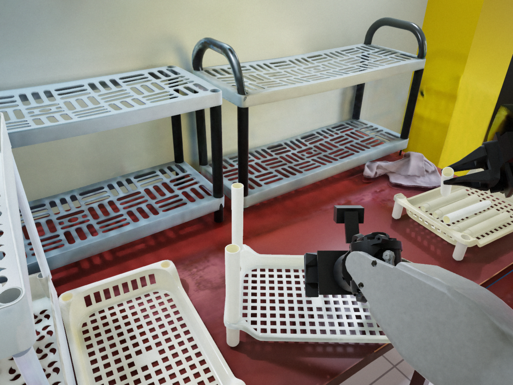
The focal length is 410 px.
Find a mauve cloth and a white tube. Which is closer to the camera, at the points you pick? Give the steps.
Mauve cloth: at (427, 175), depth ≈ 107.0 cm
White tube: at (450, 171), depth ≈ 75.0 cm
Compare the depths: 75.0 < 107.0
Answer: white tube
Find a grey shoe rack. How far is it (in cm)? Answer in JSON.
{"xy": [82, 249], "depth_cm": 72.8}
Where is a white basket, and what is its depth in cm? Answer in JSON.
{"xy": [273, 261], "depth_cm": 75.3}
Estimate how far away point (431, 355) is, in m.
0.39
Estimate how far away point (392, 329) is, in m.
0.42
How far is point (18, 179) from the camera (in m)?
0.58
